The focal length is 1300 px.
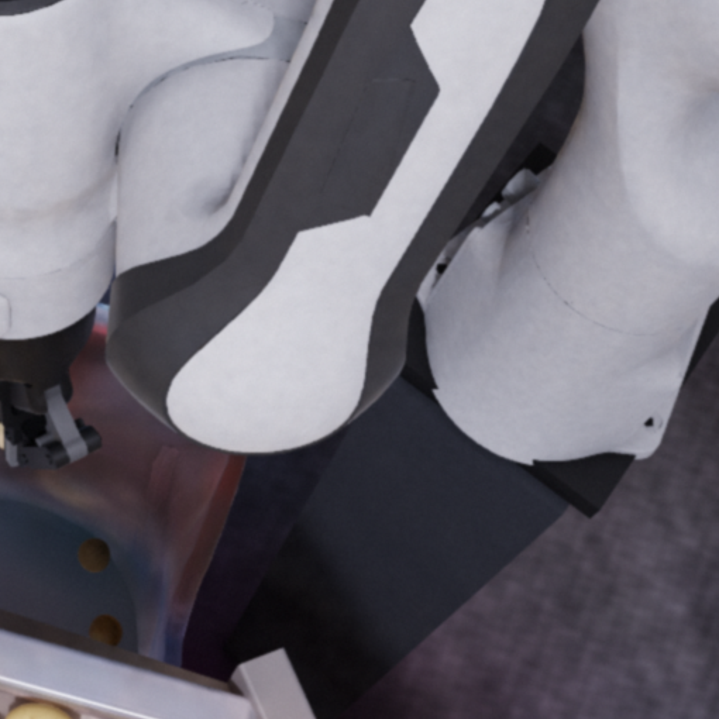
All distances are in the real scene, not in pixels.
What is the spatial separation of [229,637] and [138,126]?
96.7 centimetres

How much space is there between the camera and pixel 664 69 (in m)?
0.544

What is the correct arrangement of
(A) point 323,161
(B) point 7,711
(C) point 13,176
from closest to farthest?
(A) point 323,161 → (C) point 13,176 → (B) point 7,711

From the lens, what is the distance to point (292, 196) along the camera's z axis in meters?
0.360

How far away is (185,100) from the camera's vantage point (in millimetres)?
437

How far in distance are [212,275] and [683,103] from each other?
0.265 meters

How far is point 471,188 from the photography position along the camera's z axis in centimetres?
36.8

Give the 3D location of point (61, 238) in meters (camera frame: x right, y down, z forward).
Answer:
(-0.112, -0.045, 0.488)

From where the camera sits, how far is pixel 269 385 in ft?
1.342

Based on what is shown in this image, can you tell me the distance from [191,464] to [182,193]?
515 mm

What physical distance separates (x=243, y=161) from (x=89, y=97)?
0.056 metres

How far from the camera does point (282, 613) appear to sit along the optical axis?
119.4 cm

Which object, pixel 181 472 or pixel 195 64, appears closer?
pixel 195 64

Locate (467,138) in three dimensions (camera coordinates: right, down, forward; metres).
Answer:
(0.029, -0.058, 0.351)

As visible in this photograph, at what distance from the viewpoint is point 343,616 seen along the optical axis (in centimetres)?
111.1

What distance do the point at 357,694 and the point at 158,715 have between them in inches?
24.17

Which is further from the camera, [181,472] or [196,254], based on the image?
[181,472]

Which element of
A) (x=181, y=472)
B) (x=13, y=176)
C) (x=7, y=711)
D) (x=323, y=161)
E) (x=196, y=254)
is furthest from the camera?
(x=181, y=472)

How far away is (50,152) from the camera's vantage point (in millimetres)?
438

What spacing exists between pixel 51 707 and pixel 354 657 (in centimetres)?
55.4

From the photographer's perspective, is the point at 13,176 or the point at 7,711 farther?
the point at 7,711

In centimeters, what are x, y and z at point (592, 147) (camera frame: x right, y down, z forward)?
(10.6, -9.6, 60.3)

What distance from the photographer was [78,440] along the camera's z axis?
60.0 cm
